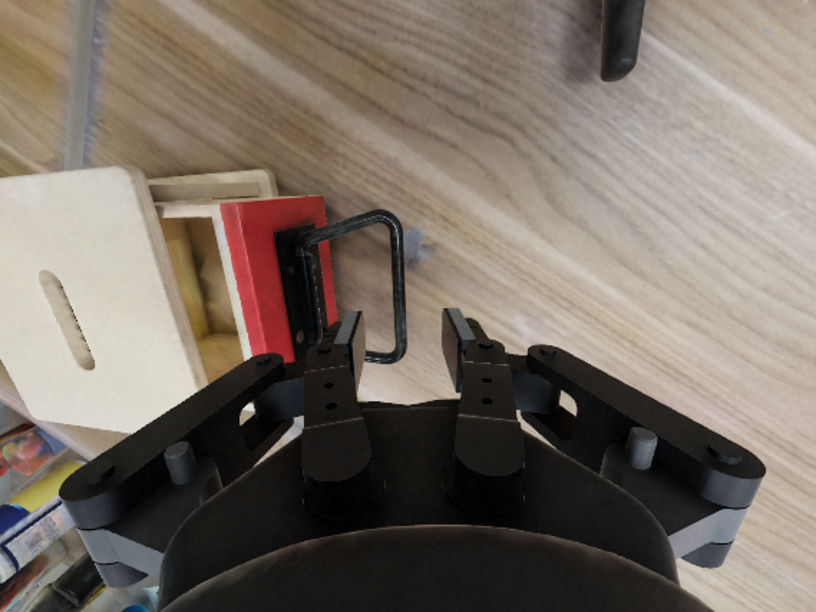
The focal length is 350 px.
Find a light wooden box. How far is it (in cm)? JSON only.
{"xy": [91, 263], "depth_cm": 17.1}
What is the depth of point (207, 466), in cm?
7.9
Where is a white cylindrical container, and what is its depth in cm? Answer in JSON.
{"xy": [12, 531], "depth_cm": 56.1}
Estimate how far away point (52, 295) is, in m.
0.192
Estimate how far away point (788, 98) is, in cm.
16.9
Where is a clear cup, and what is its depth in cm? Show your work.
Pixel: (20, 450)
Edges: (8, 439), (38, 474)
Apparent span = √((38 - 8)² + (474 - 439)²) = 46 px
True span ≈ 7.6 cm
Depth = focal length × true span / apparent span = 350 × 7.6 / 46 = 57.8 cm
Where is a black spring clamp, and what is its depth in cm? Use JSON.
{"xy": [624, 45], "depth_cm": 15.1}
